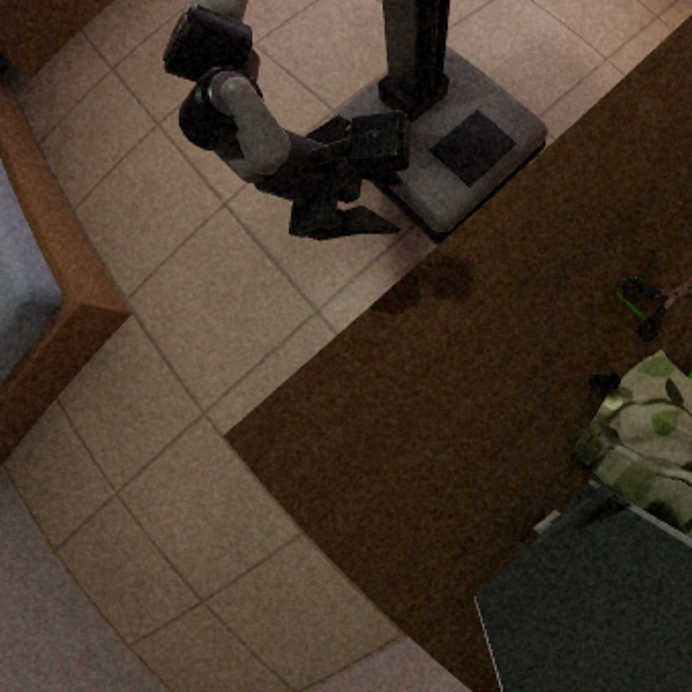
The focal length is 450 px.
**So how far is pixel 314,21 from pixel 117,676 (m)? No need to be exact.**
Approximately 2.6 meters

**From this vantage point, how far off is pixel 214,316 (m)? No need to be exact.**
Approximately 1.3 meters

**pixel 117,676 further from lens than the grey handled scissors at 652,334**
Yes

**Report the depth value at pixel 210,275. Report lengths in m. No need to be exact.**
Approximately 1.4 meters

